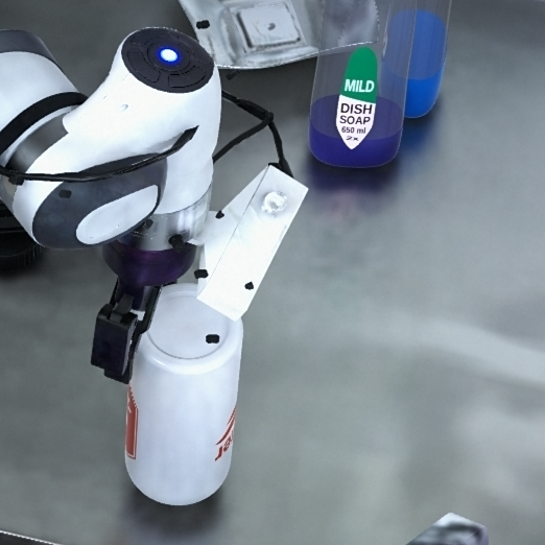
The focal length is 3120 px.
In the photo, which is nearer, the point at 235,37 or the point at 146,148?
the point at 146,148

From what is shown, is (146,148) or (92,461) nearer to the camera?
(146,148)

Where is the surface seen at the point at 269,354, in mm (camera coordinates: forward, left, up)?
(2790, 2, -73)

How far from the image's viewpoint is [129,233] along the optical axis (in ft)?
7.761

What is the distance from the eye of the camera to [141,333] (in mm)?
2463

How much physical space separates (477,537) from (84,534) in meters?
0.525

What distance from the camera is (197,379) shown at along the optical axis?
250.1 centimetres

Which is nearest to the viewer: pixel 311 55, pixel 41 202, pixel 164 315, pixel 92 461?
pixel 41 202

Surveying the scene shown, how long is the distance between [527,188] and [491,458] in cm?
31.0

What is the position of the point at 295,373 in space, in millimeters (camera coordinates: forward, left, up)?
(2779, -21, -90)

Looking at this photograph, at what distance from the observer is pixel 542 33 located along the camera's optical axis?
3043 millimetres

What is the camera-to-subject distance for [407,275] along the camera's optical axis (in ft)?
9.362

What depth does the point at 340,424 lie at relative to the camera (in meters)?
2.749

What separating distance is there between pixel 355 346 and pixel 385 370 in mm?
37

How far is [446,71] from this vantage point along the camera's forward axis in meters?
3.005

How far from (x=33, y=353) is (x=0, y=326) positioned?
0.138 feet

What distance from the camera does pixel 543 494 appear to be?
2718mm
